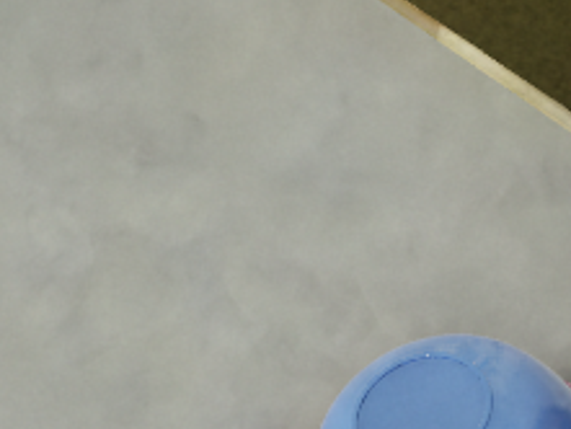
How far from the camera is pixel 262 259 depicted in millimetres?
1105

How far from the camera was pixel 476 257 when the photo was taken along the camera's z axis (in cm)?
109.7

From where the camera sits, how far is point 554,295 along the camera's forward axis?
108.2cm

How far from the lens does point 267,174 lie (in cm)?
113.1

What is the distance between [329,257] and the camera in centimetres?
110.3

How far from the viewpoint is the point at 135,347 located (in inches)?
42.66

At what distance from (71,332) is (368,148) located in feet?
0.636

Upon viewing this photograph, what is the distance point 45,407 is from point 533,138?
0.307m

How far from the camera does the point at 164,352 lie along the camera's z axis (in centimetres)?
108.1

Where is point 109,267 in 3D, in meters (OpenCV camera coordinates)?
(-0.095, 0.029, 1.108)

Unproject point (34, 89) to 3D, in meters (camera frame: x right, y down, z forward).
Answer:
(-0.142, -0.071, 1.168)

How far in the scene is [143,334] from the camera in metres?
1.087

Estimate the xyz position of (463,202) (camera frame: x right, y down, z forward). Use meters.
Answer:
(0.098, -0.006, 1.114)

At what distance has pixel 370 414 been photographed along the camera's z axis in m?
0.959
